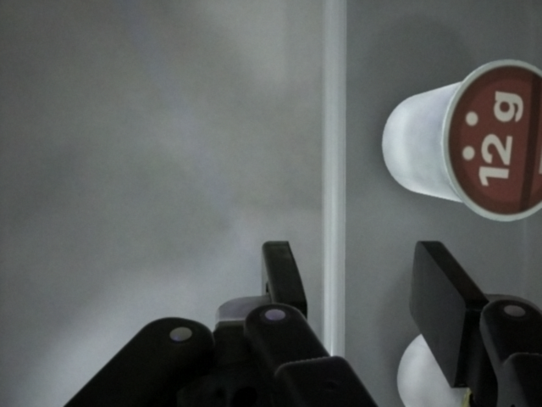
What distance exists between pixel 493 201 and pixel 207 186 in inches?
3.52

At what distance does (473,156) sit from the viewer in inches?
7.29

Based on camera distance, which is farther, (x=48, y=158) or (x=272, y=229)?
(x=272, y=229)

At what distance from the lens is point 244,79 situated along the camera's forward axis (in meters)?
0.210

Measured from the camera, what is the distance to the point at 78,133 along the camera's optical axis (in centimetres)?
19.3

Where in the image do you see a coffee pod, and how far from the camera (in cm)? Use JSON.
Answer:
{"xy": [450, 138], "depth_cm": 18.2}

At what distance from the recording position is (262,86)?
0.697 feet

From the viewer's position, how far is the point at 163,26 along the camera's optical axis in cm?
20.0

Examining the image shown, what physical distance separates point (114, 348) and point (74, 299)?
0.066ft

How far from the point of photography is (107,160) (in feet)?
0.645

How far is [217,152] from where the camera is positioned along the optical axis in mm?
209

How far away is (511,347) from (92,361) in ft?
0.435

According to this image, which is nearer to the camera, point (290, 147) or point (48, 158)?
point (48, 158)

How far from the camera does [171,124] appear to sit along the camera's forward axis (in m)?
0.203

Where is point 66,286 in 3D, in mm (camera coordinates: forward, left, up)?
(195, 63, -25)

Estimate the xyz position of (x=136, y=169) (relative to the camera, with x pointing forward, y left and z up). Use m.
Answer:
(0.200, 0.042, 0.011)

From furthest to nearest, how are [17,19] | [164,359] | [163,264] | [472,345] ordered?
1. [163,264]
2. [17,19]
3. [472,345]
4. [164,359]

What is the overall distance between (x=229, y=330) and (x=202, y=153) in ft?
0.294
